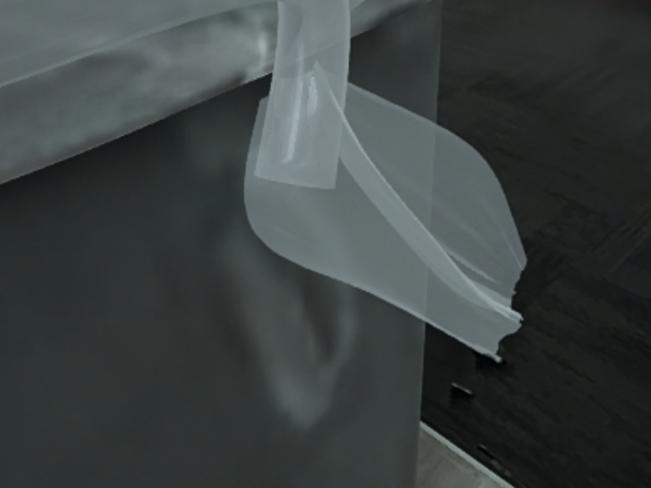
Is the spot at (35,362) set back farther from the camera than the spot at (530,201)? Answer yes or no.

no

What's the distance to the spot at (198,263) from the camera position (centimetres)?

about 19.8 cm

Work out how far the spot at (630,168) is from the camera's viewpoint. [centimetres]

about 141.5 cm

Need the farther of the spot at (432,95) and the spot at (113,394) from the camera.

the spot at (432,95)

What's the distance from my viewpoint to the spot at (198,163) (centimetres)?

about 18.2 cm

